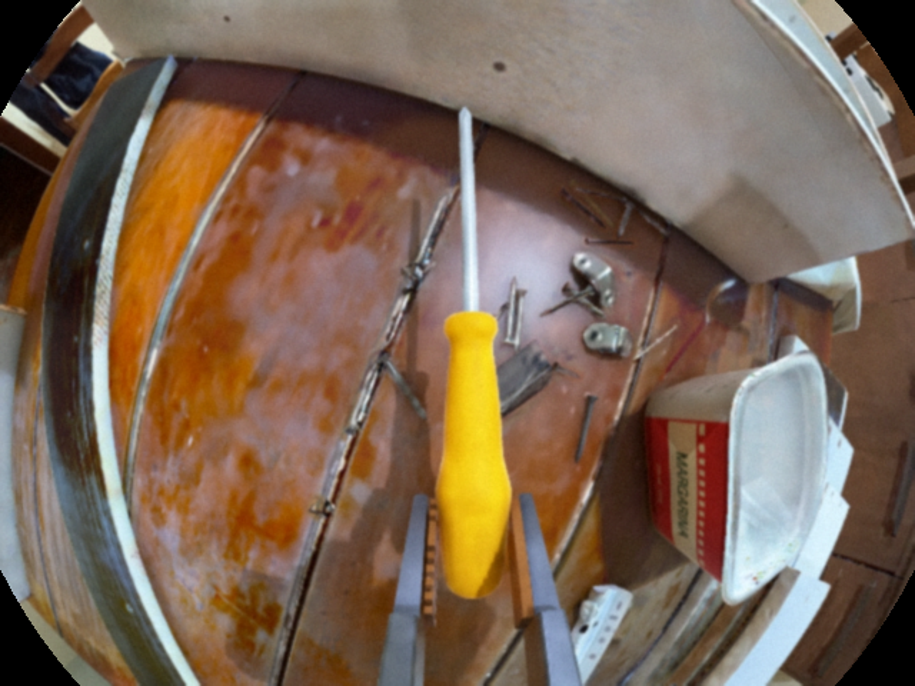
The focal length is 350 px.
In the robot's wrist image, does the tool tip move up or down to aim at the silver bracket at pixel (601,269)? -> up
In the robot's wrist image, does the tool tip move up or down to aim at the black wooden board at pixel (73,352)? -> up
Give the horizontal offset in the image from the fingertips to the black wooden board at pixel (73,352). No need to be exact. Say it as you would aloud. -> ten inches to the left
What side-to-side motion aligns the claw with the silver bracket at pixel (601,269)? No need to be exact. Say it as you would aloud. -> three inches to the right
